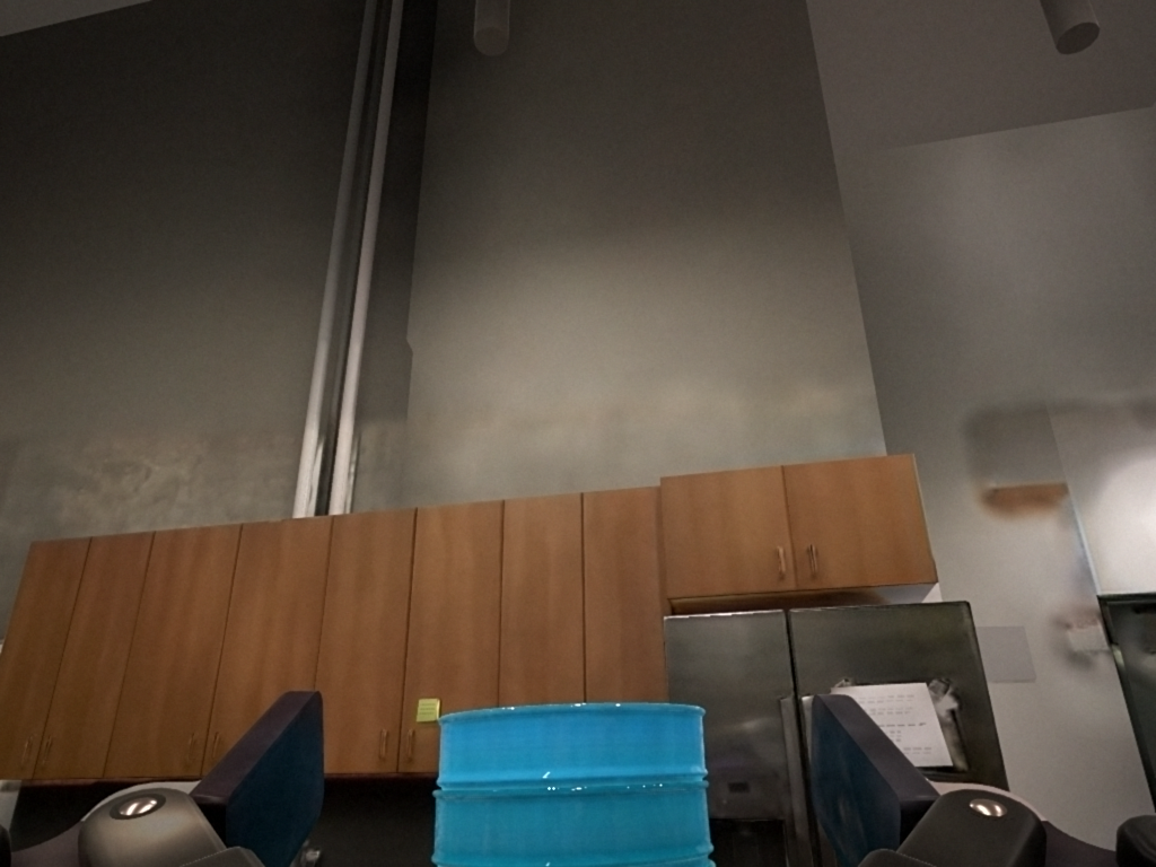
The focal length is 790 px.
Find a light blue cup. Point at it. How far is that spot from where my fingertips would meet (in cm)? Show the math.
Where the fingertips would meet: at (570, 718), depth ≈ 15.2 cm
Light blue cup: at (593, 747), depth ≈ 18.5 cm
Ahead = object depth - fingertip depth = 18.5 - 15.2 = 3.3 cm
Right of the fingertips ≈ 0.5 cm
Down from the fingertips ≈ 1.9 cm
Straight-line distance = √(ahead² + right² + down²) = √(3.3² + 0.5² + 1.9²) = 3.8 cm
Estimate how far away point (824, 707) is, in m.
0.131
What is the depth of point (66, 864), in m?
0.091
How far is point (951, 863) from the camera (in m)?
0.083
